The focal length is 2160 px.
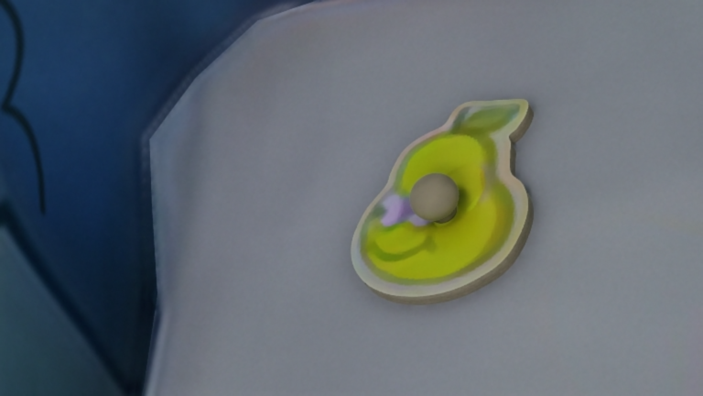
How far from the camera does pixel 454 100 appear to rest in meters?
0.580

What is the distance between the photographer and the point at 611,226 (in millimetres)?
531

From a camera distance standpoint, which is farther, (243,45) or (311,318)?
(243,45)

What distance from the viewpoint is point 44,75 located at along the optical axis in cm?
60.2

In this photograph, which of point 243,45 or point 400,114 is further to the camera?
point 243,45

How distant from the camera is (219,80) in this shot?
0.622 meters

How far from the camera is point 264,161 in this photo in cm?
59.8

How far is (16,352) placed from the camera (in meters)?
0.571

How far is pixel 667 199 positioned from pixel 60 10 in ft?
0.586

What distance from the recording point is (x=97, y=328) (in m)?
0.612

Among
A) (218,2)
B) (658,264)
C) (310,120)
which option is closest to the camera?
(658,264)

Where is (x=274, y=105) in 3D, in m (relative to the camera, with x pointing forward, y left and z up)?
(0.609, 0.022, 0.026)

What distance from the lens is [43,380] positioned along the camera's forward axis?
1.896ft

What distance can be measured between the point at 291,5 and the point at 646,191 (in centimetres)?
18.1

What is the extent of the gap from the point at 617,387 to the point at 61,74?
0.638ft

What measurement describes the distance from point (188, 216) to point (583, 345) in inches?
5.24

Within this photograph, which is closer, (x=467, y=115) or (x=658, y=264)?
(x=658, y=264)

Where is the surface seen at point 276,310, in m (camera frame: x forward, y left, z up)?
(0.563, 0.019, -0.029)

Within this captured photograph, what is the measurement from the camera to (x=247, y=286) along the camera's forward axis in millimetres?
572

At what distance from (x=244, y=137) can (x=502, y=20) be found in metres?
0.080

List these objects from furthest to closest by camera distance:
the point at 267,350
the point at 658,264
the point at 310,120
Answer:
the point at 310,120 > the point at 267,350 > the point at 658,264

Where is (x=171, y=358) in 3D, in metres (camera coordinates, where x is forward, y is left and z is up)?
(0.568, 0.047, -0.042)

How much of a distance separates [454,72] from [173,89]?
0.347 ft
